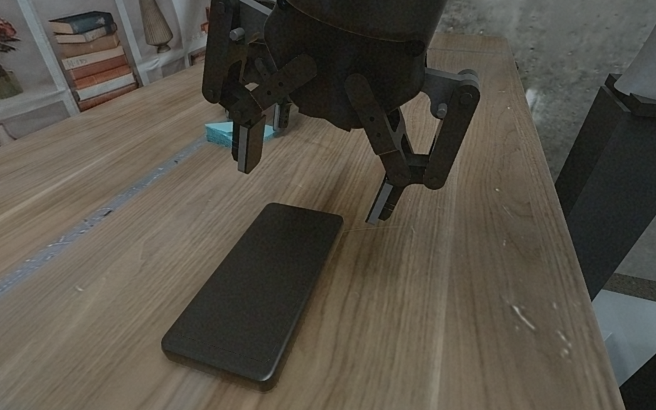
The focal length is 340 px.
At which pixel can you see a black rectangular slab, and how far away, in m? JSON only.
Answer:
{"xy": [290, 246], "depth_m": 0.294}

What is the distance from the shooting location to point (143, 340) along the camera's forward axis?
0.246 meters

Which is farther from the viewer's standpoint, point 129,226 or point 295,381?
point 129,226

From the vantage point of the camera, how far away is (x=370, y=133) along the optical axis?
173 millimetres

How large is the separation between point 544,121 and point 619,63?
0.790 ft

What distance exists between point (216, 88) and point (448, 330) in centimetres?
22.6

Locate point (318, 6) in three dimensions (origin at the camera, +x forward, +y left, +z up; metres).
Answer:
(0.126, 0.003, 0.075)

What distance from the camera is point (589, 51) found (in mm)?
990

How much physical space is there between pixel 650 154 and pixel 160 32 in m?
0.995

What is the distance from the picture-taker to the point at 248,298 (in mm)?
251

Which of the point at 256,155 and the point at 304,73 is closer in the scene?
the point at 304,73

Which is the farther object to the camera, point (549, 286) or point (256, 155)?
point (549, 286)

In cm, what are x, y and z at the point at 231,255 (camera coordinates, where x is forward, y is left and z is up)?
(28.7, 8.2, -4.3)

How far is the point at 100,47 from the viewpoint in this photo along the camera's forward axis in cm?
61.8

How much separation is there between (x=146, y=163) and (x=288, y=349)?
0.341m

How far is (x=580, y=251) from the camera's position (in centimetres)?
74.8

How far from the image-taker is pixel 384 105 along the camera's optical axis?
6.61 inches

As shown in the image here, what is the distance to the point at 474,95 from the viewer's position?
0.151 metres
